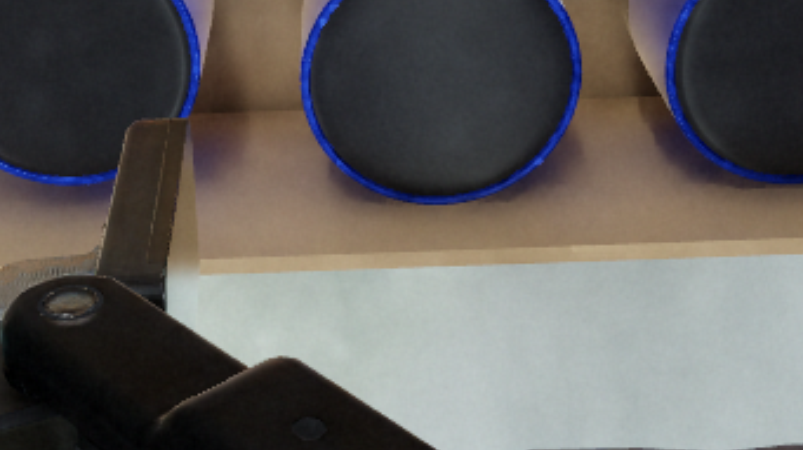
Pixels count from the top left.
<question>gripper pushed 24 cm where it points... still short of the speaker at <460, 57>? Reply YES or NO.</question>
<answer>NO</answer>
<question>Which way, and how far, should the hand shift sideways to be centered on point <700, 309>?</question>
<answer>Right: 8.4 cm</answer>
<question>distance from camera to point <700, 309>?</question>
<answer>38.3 cm</answer>
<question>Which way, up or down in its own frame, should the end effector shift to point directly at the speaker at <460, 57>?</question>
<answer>Down</answer>
